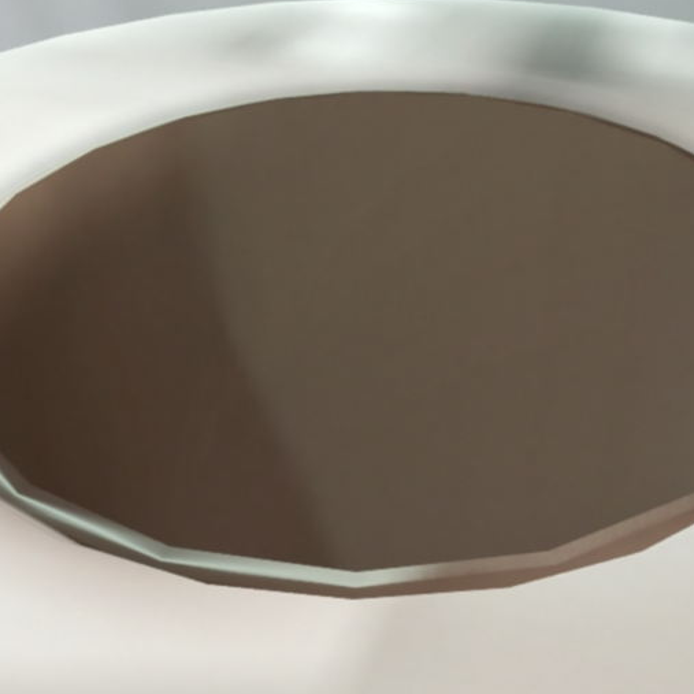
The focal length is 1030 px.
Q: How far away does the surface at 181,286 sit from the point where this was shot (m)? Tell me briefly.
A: Somewhere near 0.060 m.
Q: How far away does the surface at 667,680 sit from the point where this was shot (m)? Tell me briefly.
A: Somewhere near 0.024 m.
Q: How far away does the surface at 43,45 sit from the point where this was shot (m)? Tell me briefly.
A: Somewhere near 0.064 m.
